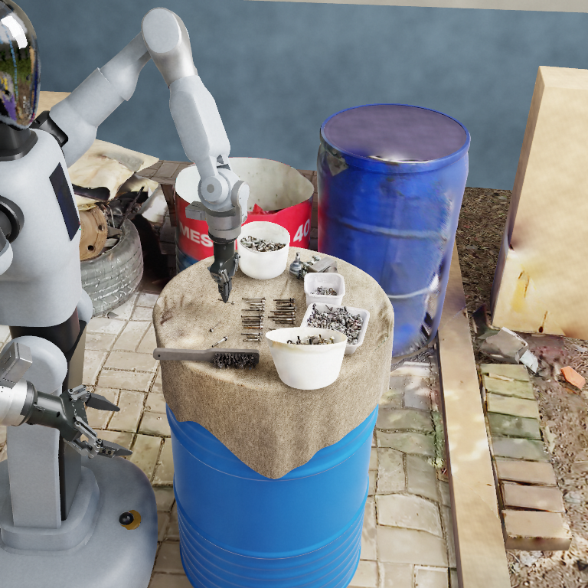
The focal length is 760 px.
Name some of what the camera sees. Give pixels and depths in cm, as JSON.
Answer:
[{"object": "white tub", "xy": [290, 359], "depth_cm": 157.7}, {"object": "grey wire brush", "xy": [249, 355], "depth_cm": 167.0}, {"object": "small white box", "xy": [336, 283], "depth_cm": 189.5}, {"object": "large white rectangular box", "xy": [352, 350], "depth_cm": 170.7}, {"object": "steel valve block", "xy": [329, 263], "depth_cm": 191.6}]

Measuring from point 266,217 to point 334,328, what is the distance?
121.5 cm

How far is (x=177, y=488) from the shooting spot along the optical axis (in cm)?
208.4

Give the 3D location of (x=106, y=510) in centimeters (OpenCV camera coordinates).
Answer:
(-52.0, 59.8, 208.8)

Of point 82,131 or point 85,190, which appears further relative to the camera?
point 85,190

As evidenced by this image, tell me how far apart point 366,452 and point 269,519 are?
303 mm

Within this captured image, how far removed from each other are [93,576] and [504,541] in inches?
50.93

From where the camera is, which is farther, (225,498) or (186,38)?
(225,498)

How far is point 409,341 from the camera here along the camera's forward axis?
121.11 inches

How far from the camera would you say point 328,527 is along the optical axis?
197.7 cm

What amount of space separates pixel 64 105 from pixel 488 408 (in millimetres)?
1943

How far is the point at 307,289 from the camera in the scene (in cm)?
189.0

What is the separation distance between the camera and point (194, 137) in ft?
5.263

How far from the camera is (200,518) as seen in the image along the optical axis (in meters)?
1.992

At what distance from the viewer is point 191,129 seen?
1605 millimetres

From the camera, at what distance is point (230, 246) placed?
5.631 ft

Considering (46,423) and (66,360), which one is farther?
(66,360)

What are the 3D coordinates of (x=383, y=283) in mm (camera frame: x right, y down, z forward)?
(340, -39, 2876)
